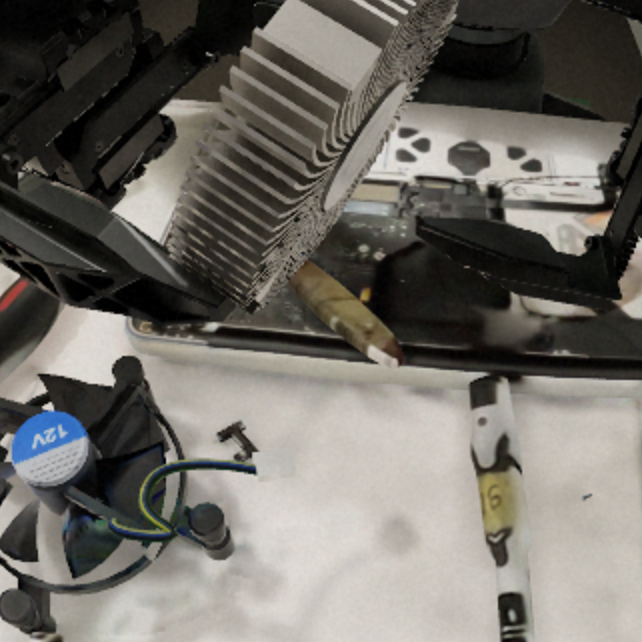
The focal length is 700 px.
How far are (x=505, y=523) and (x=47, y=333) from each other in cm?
24.7

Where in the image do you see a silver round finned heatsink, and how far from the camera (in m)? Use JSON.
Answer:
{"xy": [331, 67], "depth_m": 0.109}

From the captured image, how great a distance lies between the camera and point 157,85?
0.683 feet

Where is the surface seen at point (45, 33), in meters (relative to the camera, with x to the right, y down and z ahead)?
(-0.076, -0.072, 0.164)

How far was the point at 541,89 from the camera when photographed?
51.4 cm

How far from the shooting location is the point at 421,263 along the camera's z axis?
0.375m

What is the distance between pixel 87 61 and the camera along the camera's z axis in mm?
176

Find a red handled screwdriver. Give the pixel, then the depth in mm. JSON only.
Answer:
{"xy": [21, 339], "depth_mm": 340}

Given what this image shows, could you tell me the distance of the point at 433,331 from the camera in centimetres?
34.3

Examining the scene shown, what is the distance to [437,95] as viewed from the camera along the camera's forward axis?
1.713ft

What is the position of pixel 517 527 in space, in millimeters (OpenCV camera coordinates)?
(78, 87, 273)

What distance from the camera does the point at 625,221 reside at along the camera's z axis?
23.2 cm

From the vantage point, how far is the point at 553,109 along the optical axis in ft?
1.830

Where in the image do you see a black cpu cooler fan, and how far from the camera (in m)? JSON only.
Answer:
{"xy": [57, 455], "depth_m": 0.255}

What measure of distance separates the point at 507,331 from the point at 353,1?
0.258 m

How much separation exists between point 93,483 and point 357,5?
8.65 inches
